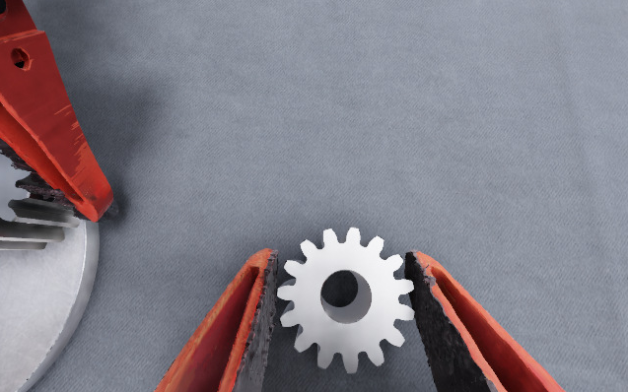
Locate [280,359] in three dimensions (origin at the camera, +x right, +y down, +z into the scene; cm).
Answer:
(-1.4, 6.8, 11.3)

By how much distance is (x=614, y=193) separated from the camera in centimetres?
12.6

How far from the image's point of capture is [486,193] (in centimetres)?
12.7

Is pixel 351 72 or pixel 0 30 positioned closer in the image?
pixel 0 30

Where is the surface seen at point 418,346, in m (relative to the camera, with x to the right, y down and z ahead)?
(0.044, 0.063, 0.113)

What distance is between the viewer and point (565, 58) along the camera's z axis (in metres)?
0.141

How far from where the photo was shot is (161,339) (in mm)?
115

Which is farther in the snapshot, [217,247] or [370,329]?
[217,247]

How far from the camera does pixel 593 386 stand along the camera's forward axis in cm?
11.0

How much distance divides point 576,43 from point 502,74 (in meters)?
0.045

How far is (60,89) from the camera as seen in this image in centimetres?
8.8

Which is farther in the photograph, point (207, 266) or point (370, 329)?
point (207, 266)

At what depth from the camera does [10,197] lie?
9.4 centimetres

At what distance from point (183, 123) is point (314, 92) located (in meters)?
0.068

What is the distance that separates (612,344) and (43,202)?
9.15 inches

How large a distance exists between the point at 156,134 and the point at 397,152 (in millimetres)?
119

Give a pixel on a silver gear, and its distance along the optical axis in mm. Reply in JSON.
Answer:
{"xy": [328, 326], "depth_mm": 80}

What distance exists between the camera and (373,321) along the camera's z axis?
0.080 m
